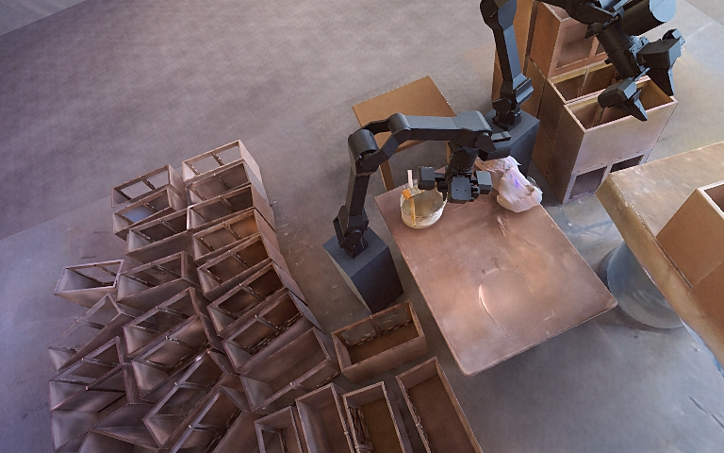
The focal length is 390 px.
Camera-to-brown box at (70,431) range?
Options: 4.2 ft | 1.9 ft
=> 4.2 ft
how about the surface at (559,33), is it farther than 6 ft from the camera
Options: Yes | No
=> No
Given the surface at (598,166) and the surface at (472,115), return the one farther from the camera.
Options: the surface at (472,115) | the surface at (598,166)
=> the surface at (598,166)
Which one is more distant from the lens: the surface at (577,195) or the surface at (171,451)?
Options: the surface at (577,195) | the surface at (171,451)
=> the surface at (577,195)
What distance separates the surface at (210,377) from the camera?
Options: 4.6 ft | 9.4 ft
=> 4.6 ft
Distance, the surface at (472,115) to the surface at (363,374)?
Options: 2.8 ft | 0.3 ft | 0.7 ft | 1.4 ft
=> 2.8 ft
